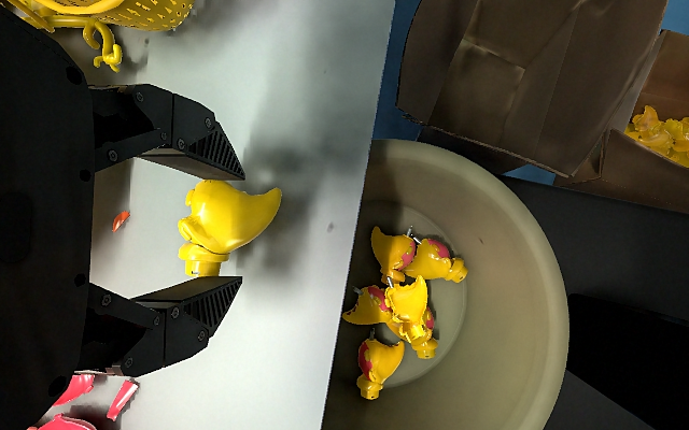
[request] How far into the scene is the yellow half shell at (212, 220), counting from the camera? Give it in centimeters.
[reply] Approximately 19 centimeters.
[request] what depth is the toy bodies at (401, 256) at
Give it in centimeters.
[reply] I'd estimate 37 centimeters.
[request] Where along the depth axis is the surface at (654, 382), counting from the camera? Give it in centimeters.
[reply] 41 centimeters, roughly.
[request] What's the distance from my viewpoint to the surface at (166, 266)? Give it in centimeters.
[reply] About 23 centimeters.
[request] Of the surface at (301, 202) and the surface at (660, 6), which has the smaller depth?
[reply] Looks like the surface at (301, 202).
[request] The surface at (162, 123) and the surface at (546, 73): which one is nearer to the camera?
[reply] Looks like the surface at (162, 123).
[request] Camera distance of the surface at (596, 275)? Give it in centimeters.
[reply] It's about 61 centimeters away.
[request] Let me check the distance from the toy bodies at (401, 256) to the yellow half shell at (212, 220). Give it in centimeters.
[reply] ~24 centimeters
